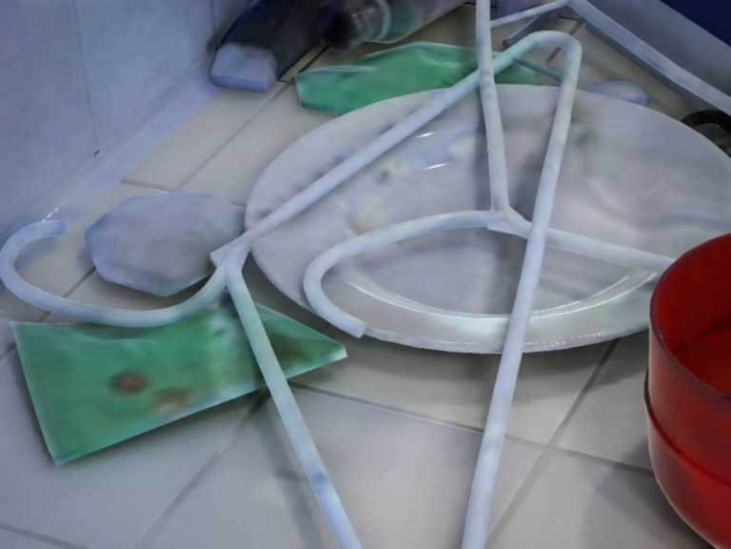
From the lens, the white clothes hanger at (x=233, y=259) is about 78.4 centimetres away.
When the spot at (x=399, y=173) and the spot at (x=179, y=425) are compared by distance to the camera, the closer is the spot at (x=179, y=425).
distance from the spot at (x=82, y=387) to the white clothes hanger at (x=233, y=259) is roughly 8.4 centimetres
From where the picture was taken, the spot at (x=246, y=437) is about 72.6 centimetres away.
